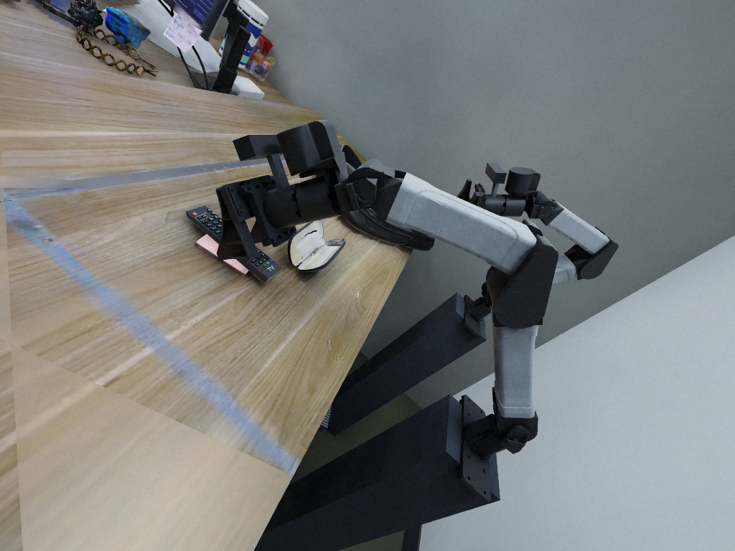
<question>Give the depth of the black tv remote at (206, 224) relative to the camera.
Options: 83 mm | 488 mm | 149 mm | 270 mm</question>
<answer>488 mm</answer>
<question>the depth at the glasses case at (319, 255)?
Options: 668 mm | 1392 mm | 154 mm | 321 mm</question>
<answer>668 mm</answer>
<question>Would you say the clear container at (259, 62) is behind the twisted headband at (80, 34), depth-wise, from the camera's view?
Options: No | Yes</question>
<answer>Yes</answer>
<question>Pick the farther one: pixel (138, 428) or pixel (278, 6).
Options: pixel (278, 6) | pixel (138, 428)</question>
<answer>pixel (278, 6)</answer>
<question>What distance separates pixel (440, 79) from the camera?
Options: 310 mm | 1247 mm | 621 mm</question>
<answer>1247 mm</answer>
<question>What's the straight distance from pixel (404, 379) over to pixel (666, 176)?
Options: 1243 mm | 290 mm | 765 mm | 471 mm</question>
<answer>1243 mm</answer>
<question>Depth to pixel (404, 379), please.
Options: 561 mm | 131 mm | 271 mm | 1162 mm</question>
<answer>1162 mm</answer>
